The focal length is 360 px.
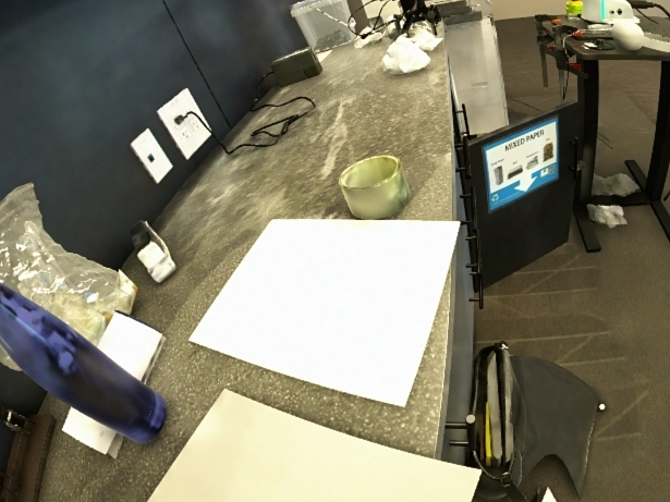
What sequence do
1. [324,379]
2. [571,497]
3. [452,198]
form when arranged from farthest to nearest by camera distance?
[571,497]
[452,198]
[324,379]

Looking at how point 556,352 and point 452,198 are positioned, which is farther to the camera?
point 556,352

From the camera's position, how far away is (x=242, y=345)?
0.386 meters

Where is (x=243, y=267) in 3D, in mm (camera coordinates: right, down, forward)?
(-128, 23, 488)

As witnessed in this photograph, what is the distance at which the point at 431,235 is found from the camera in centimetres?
40.4

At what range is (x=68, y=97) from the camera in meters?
0.519

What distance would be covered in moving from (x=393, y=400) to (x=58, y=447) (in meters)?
0.494

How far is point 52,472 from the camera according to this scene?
32.9 cm

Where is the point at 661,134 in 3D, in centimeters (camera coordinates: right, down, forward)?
(135.6, -49.4, 99.2)

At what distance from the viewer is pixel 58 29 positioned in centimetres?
46.8

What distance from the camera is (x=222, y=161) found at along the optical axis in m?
0.827

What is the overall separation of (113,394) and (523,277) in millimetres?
1385

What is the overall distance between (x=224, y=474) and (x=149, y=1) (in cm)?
100.7

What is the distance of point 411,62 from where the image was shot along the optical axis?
816 mm

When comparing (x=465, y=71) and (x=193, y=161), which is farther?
(x=465, y=71)

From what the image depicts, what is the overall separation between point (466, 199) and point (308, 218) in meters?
0.589

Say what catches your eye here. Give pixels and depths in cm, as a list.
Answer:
- white crumpled paper (412,60): 81.3 cm
- white flat paper sheet (330,290): 40.0 cm
- clear plastic bucket (324,21): 131.2 cm
- blue bottle (117,407): 28.8 cm
- shoulder bag (533,427): 75.9 cm

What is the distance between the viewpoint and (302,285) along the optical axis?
0.421 meters
